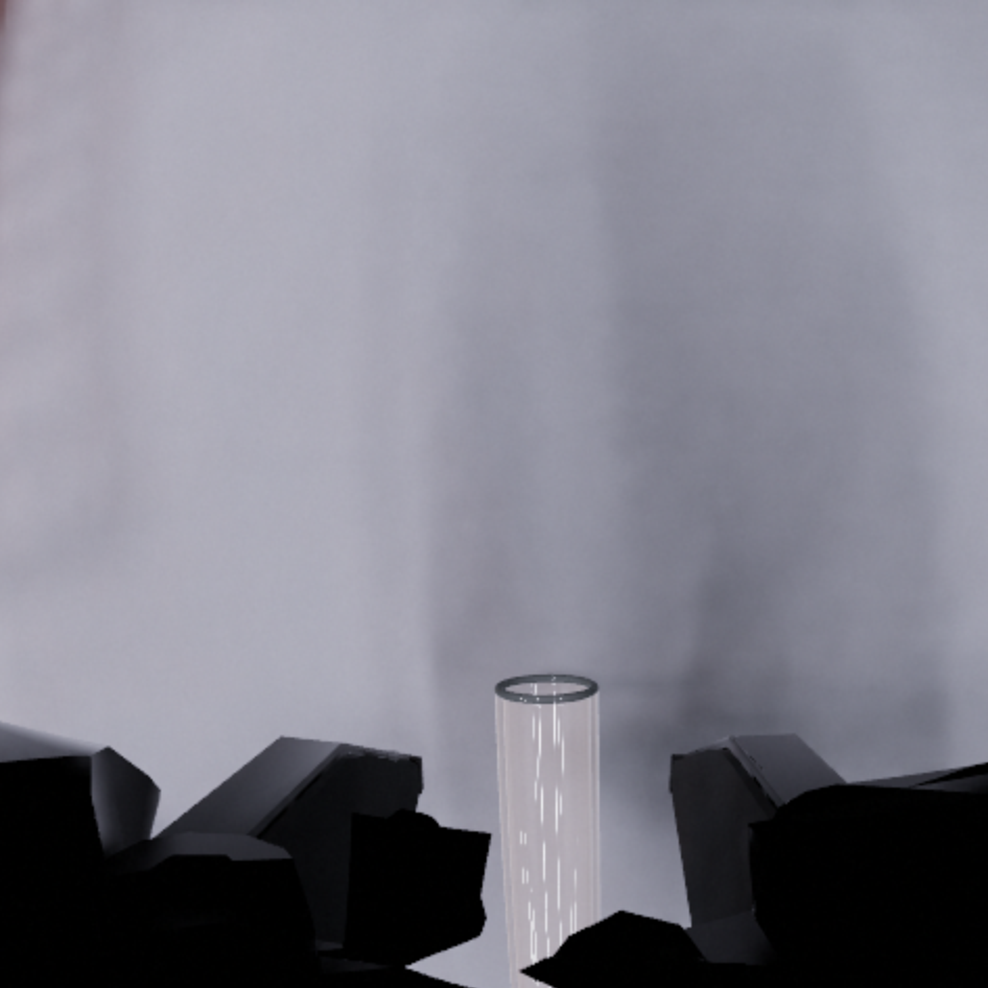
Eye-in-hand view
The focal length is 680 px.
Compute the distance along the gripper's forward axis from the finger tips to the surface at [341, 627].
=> 1.4 cm
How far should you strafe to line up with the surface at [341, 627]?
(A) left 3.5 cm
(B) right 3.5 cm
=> A
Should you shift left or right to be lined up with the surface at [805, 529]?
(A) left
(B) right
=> B
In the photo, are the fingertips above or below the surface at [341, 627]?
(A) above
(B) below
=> B
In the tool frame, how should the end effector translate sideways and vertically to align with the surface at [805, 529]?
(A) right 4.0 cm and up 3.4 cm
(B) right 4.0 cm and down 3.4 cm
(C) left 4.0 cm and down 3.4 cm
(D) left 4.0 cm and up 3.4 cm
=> A
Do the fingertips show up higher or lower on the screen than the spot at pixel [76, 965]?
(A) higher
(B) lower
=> A
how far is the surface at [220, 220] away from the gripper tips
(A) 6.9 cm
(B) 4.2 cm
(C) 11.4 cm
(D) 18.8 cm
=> C
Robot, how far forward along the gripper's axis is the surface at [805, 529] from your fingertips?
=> 1.4 cm
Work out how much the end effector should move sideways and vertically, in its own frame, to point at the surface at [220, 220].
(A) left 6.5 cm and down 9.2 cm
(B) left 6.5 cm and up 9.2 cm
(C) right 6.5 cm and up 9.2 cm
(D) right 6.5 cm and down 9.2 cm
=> B
